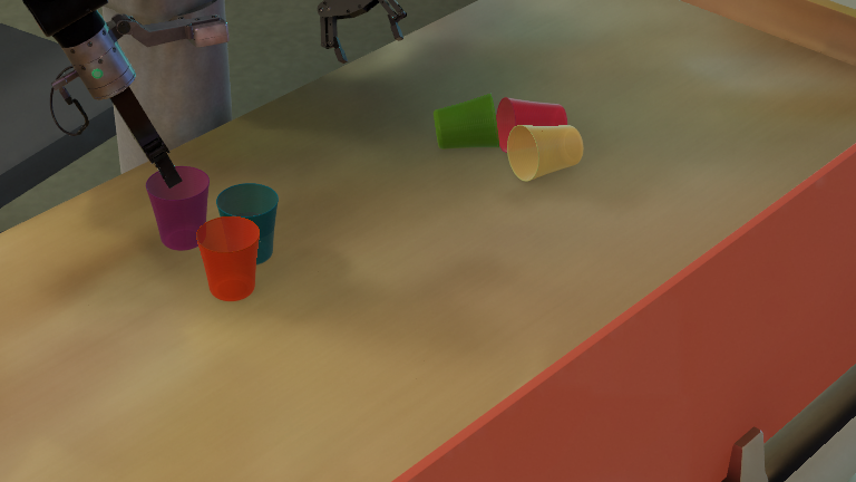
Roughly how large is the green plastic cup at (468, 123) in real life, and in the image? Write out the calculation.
Physical size ~ 8.1 cm
Endpoints: (435, 129), (495, 120)
Size in pixels = sqrt((495 - 435)**2 + (129 - 120)**2) = 61 px
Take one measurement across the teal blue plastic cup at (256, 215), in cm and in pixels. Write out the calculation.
Physical size ~ 8.2 cm
Endpoints: (233, 185), (274, 238)
Size in pixels = sqrt((274 - 233)**2 + (238 - 185)**2) = 67 px
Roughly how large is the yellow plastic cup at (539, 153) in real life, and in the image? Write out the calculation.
Physical size ~ 10.0 cm
Endpoints: (507, 153), (582, 153)
Size in pixels = 582 - 507 = 75 px
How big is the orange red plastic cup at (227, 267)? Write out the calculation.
Physical size ~ 10.0 cm
Endpoints: (227, 216), (227, 300)
Size in pixels = 300 - 216 = 84 px
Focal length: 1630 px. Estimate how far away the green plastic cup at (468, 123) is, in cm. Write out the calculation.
Distance from the camera = focal length * physical size / size in pixels = 1630 * 8.1 / 61 = 216.4 cm
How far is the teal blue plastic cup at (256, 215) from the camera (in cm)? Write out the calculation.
Distance from the camera = focal length * physical size / size in pixels = 1630 * 8.2 / 67 = 199.5 cm
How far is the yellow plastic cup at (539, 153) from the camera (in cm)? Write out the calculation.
Distance from the camera = focal length * physical size / size in pixels = 1630 * 10.0 / 75 = 217.3 cm
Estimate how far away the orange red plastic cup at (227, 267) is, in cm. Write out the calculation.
Distance from the camera = focal length * physical size / size in pixels = 1630 * 10.0 / 84 = 194.0 cm
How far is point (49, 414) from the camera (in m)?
1.758
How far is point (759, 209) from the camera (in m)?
2.096
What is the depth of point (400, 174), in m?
2.159
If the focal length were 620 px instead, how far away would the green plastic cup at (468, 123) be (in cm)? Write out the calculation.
Distance from the camera = focal length * physical size / size in pixels = 620 * 8.1 / 61 = 82.3 cm
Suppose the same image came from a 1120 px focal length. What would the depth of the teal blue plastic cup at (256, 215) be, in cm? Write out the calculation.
Distance from the camera = focal length * physical size / size in pixels = 1120 * 8.2 / 67 = 137.1 cm
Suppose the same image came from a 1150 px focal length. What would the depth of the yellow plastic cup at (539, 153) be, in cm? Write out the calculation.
Distance from the camera = focal length * physical size / size in pixels = 1150 * 10.0 / 75 = 153.3 cm
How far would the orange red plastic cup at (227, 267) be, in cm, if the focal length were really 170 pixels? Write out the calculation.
Distance from the camera = focal length * physical size / size in pixels = 170 * 10.0 / 84 = 20.2 cm
